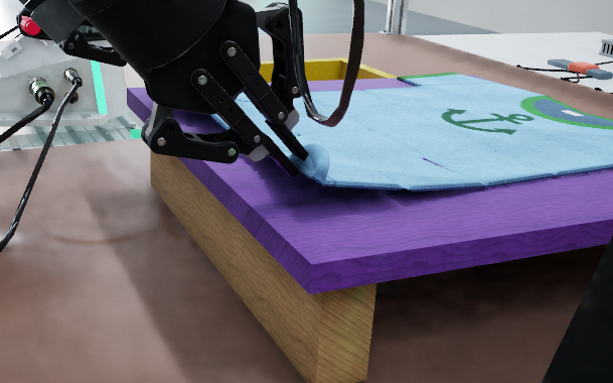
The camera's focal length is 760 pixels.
1. What's farther from the viewpoint: point [33, 36] or point [277, 363]?
1) point [277, 363] 2) point [33, 36]
2
2. Who's farther from the camera here, point [365, 252] or point [440, 57]?
1) point [365, 252] 2) point [440, 57]
2
3. Point [45, 242] and point [396, 102]: which of them is farther from the lens?
1) point [45, 242] 2) point [396, 102]
2
4. In this picture, how far from the camera is point [66, 219]?
1) 0.392m 2) 0.757m
2
